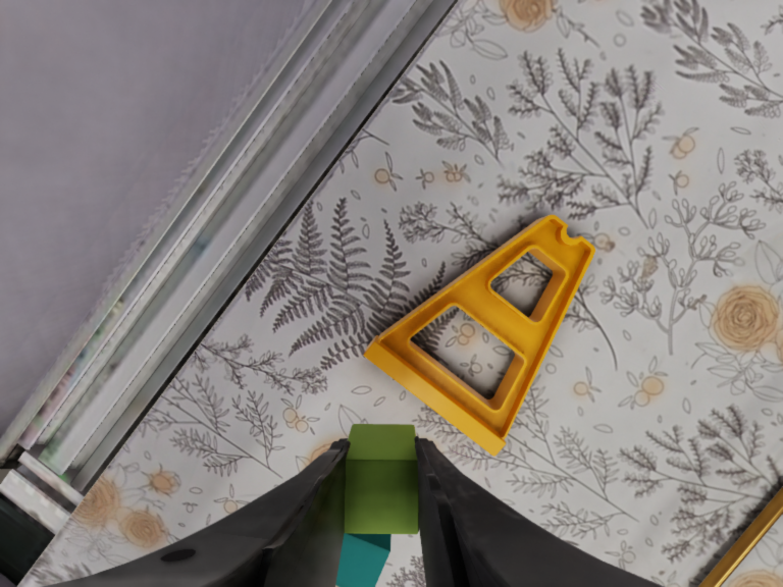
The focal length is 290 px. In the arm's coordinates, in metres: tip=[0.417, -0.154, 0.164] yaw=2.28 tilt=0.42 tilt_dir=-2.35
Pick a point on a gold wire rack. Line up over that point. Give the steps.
Gold wire rack: pixel (747, 539)
Where the gripper would land: (390, 367)
Error right in the picture ~ 0.218 m
Error up in the picture ~ -0.104 m
Picture right, in the arm's axes = (cos(yaw), sin(yaw)) = (cos(2.28), sin(2.28)) = (-0.651, 0.759)
Picture up, in the arm's axes = (-sin(yaw), cos(yaw)) = (-0.759, -0.651)
Move = error right * picture right + error up * picture up = 0.218 * (-0.651, 0.759) + (-0.104) * (-0.759, -0.651) = (-0.063, 0.233) m
Target = tip + move = (0.417, -0.154) + (-0.063, 0.233) = (0.354, 0.079) m
Length of the move = sqrt((-0.063)**2 + 0.233**2) = 0.241 m
Lined up before the move (within 0.02 m)? 0.241 >= 0.02, so no
